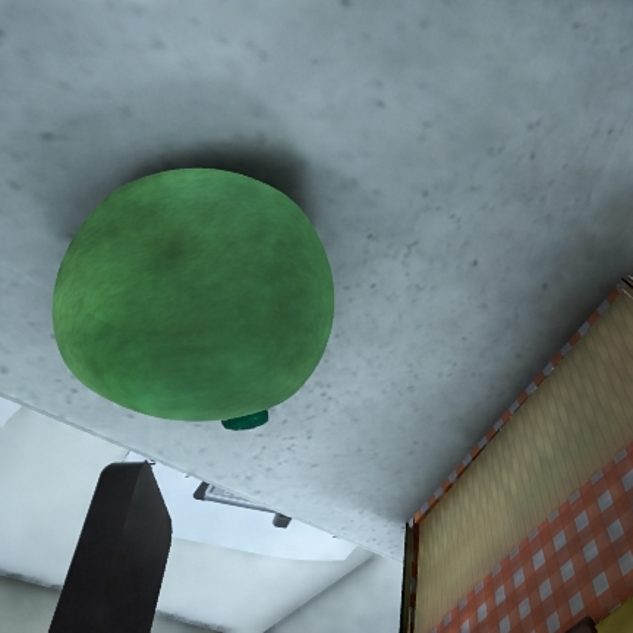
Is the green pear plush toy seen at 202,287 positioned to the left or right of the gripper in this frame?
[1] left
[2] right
1
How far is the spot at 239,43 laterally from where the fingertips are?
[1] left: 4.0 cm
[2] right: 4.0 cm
1
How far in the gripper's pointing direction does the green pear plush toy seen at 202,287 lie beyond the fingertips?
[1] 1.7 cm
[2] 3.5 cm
2
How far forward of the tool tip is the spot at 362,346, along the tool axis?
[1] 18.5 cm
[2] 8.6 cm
2
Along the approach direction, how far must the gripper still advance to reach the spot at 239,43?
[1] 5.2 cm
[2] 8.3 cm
2
